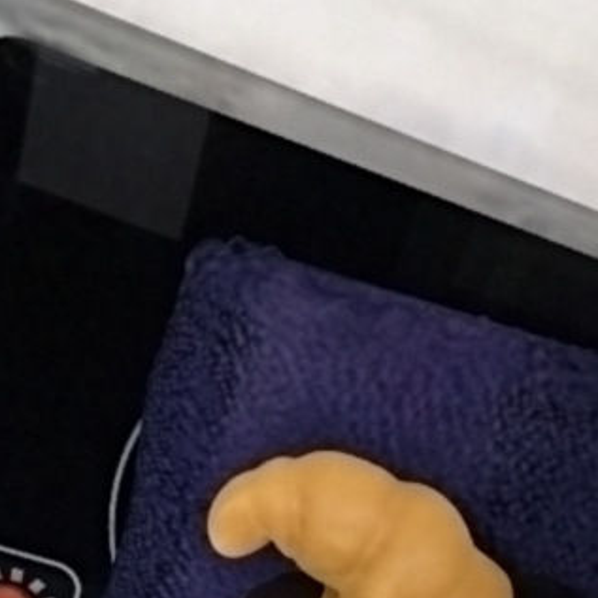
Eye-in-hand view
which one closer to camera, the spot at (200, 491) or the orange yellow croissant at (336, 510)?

The orange yellow croissant at (336, 510) sits closer.

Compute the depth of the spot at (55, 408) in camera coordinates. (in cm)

13.7 cm, roughly.

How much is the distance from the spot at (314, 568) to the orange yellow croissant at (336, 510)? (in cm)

1.1 cm

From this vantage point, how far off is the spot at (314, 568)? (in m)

Close to 0.089 m.

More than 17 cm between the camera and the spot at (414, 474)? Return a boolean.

false

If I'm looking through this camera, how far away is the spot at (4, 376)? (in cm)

It's 13.8 cm away.

